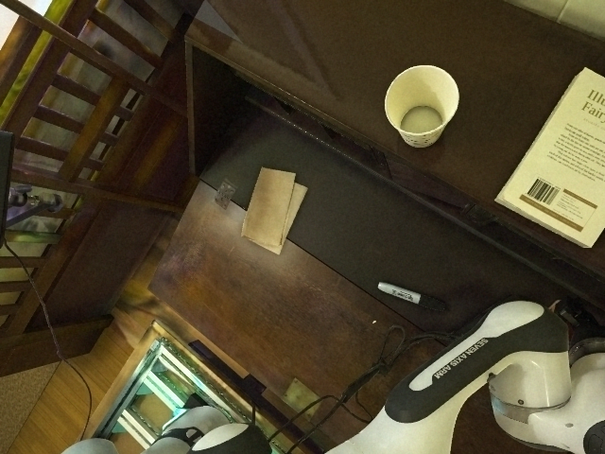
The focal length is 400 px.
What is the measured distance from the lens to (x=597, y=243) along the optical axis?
0.535 m

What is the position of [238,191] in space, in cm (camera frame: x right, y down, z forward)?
(-15.2, -8.5, 96.7)

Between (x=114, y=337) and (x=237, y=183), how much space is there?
1434 millimetres

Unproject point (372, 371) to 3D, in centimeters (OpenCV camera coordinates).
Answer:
(13.8, 28.3, 79.5)

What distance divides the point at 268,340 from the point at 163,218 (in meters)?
1.173

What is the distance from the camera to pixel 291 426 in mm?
1012

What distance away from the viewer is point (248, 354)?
38.30 inches

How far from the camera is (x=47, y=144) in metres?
1.191

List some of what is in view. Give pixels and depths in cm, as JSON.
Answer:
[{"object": "tan folded paper", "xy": [279, 186], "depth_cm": 93.0}, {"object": "white patterned cup", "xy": [418, 94], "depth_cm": 56.9}, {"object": "marker", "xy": [415, 297], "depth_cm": 82.0}]

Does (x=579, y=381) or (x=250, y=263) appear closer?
(x=579, y=381)

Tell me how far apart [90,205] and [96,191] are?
16.9 cm

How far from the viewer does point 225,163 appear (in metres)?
0.982

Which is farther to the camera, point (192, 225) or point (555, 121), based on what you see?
point (192, 225)

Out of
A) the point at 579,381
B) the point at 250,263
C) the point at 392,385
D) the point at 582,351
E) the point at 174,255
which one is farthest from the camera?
the point at 174,255

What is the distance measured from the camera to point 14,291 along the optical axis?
55.14 inches

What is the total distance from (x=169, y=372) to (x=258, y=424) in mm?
271

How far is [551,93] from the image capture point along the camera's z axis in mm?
563

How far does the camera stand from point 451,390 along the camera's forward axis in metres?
0.443
